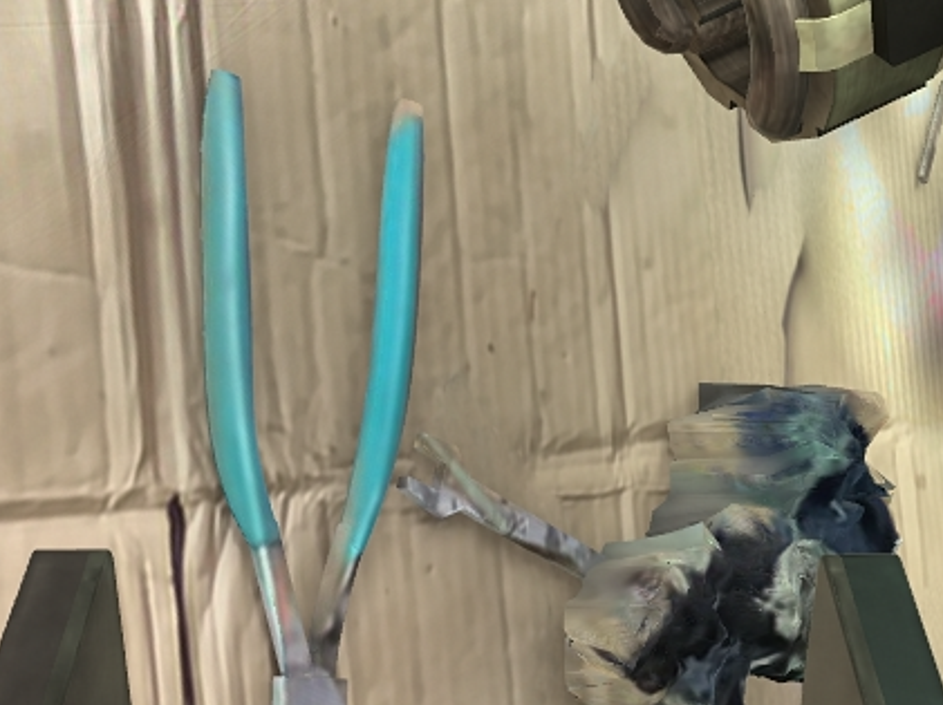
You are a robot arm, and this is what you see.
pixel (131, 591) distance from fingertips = 36.4 cm
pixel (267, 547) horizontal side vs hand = left
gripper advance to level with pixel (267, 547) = 31.5 cm
